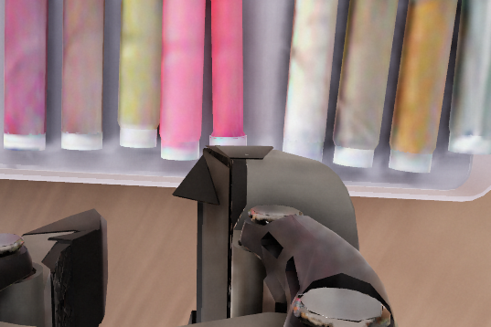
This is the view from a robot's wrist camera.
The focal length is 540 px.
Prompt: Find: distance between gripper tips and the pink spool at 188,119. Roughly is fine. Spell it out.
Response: Five centimetres.

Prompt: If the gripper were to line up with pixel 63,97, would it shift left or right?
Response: Left.

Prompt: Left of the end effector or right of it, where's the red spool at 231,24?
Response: Right.

